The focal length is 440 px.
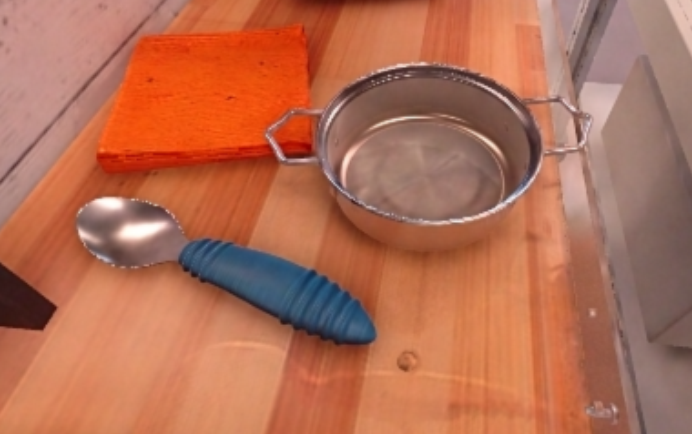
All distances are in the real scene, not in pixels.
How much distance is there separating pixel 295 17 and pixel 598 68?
103.1 cm

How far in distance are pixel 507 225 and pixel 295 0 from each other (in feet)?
0.752

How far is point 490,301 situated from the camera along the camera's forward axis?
166 millimetres

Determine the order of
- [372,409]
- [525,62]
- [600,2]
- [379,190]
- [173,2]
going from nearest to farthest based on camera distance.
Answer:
[372,409] → [379,190] → [525,62] → [173,2] → [600,2]

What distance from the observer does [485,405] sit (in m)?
0.145

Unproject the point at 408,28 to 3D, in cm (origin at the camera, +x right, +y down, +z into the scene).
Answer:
(4.6, -12.6, 28.5)

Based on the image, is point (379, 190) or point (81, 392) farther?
point (379, 190)

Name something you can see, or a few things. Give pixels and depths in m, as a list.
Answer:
- orange folded cloth [243,73]: 0.253 m
- silver metal pan [379,165]: 0.214 m
- spoon [263,279]: 0.165 m

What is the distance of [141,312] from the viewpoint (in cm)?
18.4

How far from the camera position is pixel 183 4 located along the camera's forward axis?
318 millimetres

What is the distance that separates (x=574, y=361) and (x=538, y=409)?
0.023 m

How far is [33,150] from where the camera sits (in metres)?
0.227

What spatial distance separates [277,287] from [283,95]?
11.7 cm

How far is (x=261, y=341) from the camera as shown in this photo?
0.170 meters

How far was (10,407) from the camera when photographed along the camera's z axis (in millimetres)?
169

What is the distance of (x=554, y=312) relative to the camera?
0.160 meters

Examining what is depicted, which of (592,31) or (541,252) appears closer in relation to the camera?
(541,252)

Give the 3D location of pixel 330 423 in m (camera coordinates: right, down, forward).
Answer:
(-0.002, 0.069, 0.150)
